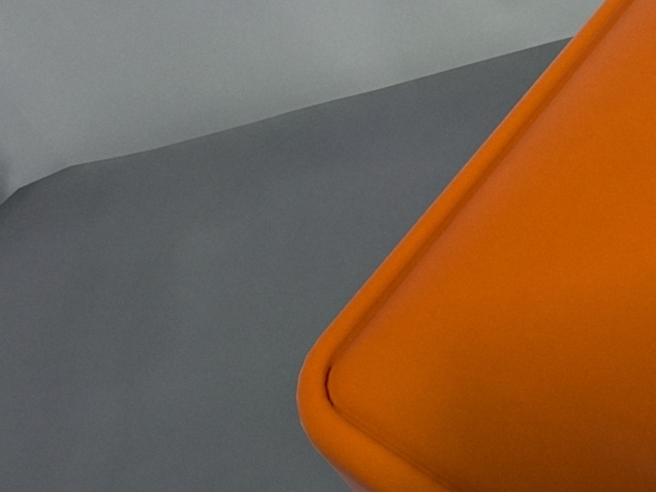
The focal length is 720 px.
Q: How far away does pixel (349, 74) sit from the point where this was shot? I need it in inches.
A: 8.1 inches.
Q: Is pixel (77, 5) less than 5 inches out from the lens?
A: No.
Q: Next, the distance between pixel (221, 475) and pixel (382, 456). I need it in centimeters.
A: 10.0 centimeters.
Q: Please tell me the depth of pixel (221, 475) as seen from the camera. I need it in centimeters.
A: 14.1 centimeters.
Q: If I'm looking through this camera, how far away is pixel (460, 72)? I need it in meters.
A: 0.194 meters.
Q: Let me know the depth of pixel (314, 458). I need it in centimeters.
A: 13.6 centimeters.
